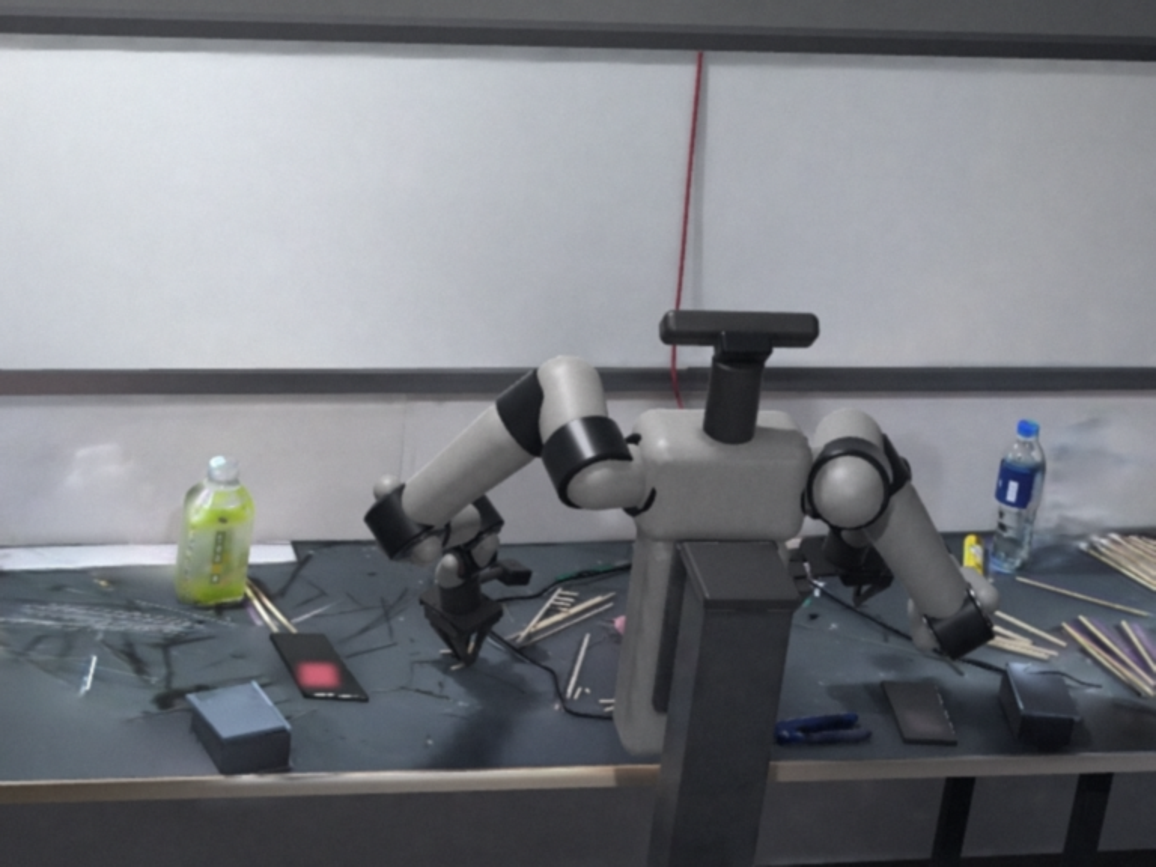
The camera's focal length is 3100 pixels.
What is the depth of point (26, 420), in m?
4.22
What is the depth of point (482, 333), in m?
4.32
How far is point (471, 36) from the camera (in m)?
4.10
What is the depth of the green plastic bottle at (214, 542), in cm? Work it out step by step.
Real size ≈ 17.6 cm
Edges: (206, 604), (222, 481)
Size in the image = √((222 - 206)² + (604 - 481)²) = 124 px
Distance = focal length · real size / size in the image = 3100 · 17.6 / 124 = 440.0 cm
